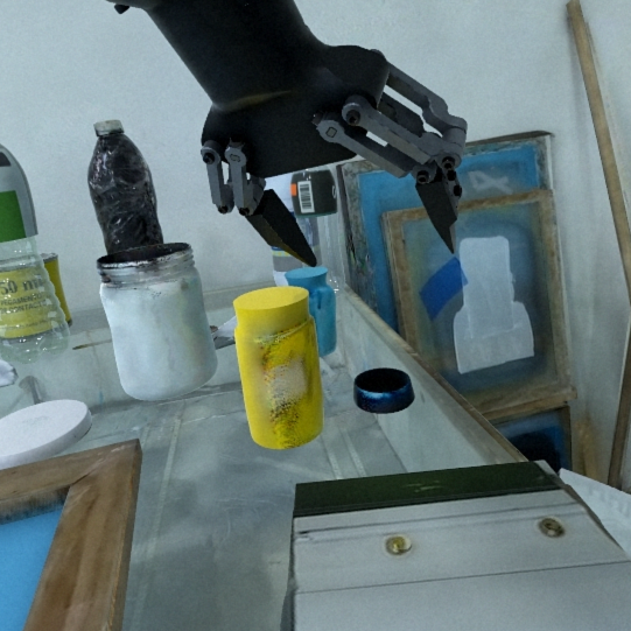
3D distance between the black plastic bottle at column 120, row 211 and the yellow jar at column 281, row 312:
35.9 centimetres
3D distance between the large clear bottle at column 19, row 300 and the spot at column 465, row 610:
54.4 centimetres
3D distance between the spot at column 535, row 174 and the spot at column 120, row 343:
91.6 centimetres
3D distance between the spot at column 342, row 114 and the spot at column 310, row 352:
18.2 centimetres
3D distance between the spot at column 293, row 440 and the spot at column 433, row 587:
15.2 centimetres
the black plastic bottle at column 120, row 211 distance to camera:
57.0 centimetres
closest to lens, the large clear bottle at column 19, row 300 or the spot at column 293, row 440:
the spot at column 293, row 440
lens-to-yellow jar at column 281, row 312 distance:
31.2 centimetres
